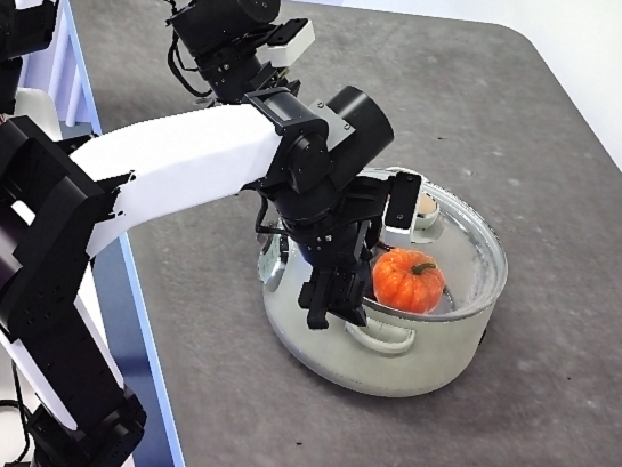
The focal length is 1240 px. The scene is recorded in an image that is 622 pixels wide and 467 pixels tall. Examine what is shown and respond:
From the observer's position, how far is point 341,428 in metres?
1.278

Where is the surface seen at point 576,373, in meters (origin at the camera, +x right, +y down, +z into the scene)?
(0.311, 0.164, 1.447)

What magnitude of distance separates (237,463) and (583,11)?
1042 millimetres

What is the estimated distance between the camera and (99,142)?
83.1 centimetres

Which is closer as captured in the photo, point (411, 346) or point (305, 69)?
point (411, 346)

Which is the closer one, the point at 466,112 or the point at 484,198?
the point at 484,198

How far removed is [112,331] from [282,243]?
1.125 metres

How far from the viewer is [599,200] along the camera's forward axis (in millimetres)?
1747

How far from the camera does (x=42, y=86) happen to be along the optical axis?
2727 millimetres

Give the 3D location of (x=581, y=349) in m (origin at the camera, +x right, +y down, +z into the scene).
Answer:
(0.324, 0.139, 1.483)

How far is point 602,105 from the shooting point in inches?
73.86

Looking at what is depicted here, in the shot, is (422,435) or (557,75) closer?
(422,435)

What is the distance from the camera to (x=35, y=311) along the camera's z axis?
80.5cm

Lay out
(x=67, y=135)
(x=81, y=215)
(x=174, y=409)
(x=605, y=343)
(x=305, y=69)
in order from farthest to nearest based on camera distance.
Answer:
1. (x=67, y=135)
2. (x=305, y=69)
3. (x=605, y=343)
4. (x=174, y=409)
5. (x=81, y=215)

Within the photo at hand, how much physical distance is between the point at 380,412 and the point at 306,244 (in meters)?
0.324

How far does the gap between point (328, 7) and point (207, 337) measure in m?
0.797

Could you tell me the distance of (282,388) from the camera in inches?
51.10

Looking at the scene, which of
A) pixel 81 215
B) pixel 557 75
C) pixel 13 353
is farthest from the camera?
pixel 557 75

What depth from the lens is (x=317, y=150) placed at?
3.149 ft

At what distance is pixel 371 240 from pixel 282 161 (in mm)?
192

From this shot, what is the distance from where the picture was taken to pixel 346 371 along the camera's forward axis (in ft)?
4.194

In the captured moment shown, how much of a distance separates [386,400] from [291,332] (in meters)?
0.129

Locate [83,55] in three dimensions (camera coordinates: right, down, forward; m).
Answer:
(-0.305, -0.239, 1.664)
